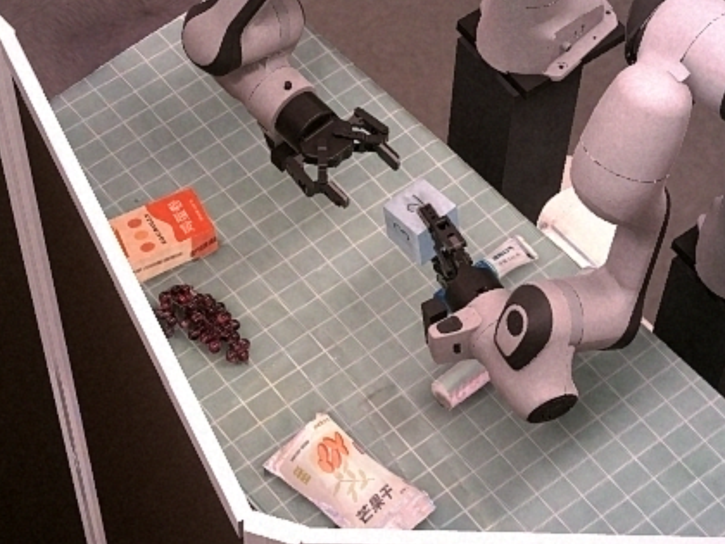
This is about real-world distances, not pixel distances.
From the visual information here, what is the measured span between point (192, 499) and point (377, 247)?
116.2 centimetres

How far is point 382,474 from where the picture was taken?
265.8cm

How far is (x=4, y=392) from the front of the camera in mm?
2531

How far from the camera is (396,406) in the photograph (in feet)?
8.985

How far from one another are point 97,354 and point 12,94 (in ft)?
0.974

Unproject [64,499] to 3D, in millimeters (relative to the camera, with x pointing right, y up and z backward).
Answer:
(-402, -307, -2698)

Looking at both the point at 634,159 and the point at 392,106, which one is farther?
the point at 392,106

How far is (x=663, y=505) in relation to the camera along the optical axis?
266.7 centimetres

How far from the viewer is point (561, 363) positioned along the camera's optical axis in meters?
2.449

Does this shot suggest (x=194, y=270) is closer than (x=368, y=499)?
No

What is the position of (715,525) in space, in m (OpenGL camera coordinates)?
(0.466, -0.335, -2.652)

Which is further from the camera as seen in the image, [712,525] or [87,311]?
[712,525]

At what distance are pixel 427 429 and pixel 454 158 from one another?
45.7cm

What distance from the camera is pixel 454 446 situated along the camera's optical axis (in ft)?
8.883

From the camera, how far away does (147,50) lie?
3.065 meters

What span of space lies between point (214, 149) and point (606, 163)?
2.800ft

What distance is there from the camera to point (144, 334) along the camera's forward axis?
1634 millimetres
